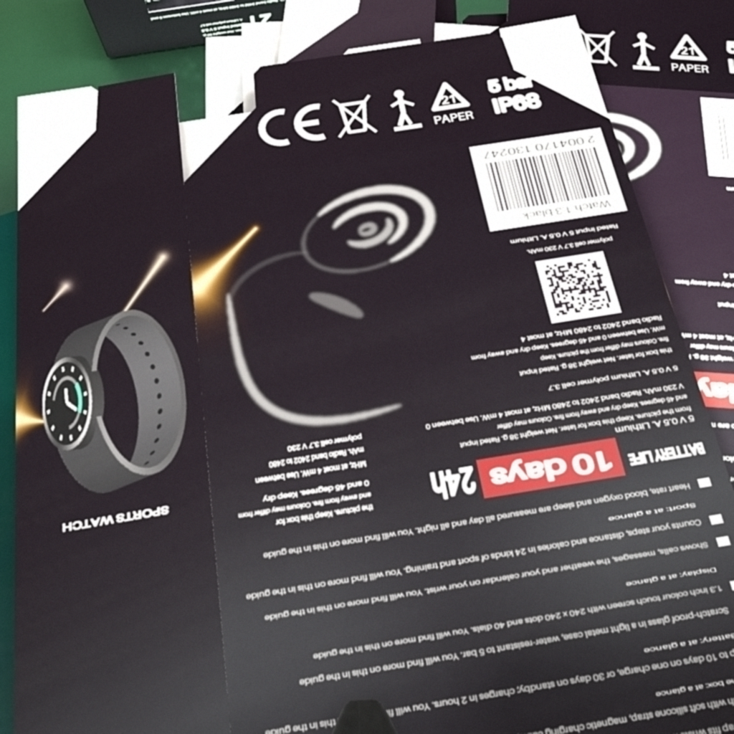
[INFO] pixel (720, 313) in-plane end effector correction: Right by 3.1 inches, up by 1.4 inches.
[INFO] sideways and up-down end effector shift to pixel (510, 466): Right by 1.2 inches, up by 0.5 inches.
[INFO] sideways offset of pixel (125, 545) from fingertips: Left by 1.8 inches.
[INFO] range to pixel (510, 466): 5.9 inches.
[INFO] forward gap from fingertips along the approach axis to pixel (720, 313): 3.2 inches.
